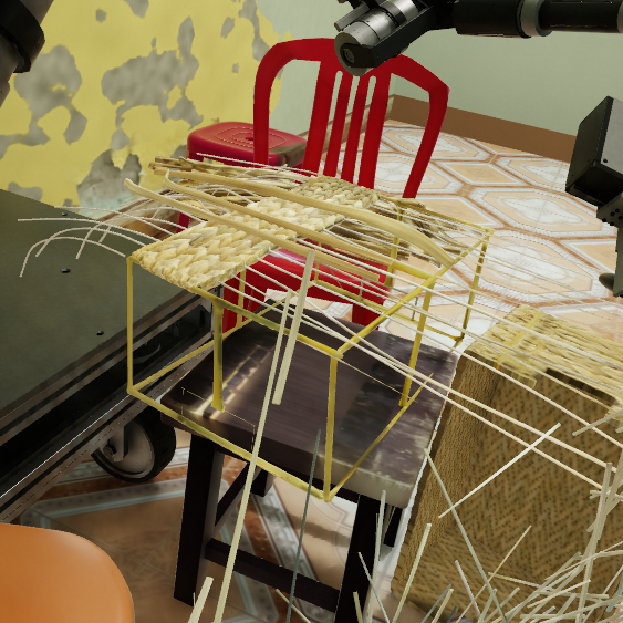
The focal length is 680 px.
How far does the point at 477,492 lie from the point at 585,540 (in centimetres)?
16.3

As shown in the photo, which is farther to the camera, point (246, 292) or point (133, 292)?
point (246, 292)

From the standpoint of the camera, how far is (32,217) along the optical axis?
99.6cm

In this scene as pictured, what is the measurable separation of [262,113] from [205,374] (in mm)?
666

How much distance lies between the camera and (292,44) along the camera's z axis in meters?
1.273

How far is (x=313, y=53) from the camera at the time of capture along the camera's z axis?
129.4 cm

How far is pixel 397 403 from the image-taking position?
2.572 feet

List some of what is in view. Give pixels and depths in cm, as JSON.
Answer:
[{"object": "red plastic chair", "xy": [317, 49], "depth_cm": 129.3}, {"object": "reeds", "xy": [590, 558], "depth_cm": 35.4}]

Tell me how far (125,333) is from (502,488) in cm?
58.2

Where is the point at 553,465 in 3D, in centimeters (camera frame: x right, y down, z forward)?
(33.0, 21.0, 91.9)

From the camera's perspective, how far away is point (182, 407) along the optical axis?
2.310 feet

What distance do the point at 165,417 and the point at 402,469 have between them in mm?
260

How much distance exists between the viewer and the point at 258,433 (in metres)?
0.309

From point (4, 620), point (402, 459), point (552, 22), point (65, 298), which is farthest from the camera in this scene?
point (65, 298)

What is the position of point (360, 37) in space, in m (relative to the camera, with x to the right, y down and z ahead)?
(0.060, -0.340, 0.847)

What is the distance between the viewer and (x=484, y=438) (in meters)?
0.981

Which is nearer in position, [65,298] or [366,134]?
[65,298]

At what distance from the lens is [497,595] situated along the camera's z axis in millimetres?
958
